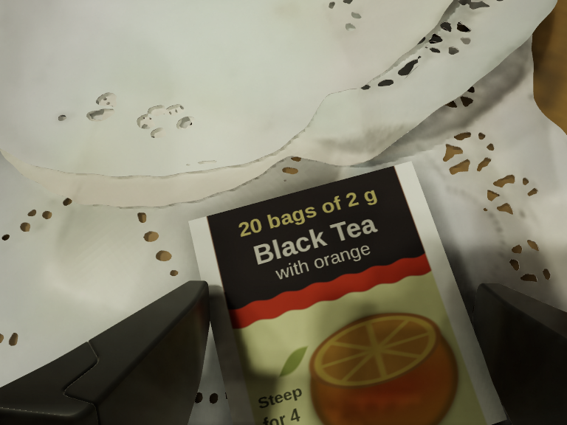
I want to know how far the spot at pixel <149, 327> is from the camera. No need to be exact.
The camera is 8 cm from the spot at pixel <149, 327>.
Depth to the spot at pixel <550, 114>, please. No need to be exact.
The spot at pixel <550, 114> sits about 14 cm away.
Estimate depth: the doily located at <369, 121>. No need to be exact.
It's roughly 13 cm from the lens.
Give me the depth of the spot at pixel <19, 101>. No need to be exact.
Close to 14 cm.
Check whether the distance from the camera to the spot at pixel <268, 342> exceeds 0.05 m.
Yes.
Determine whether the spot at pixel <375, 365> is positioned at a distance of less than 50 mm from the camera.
No.
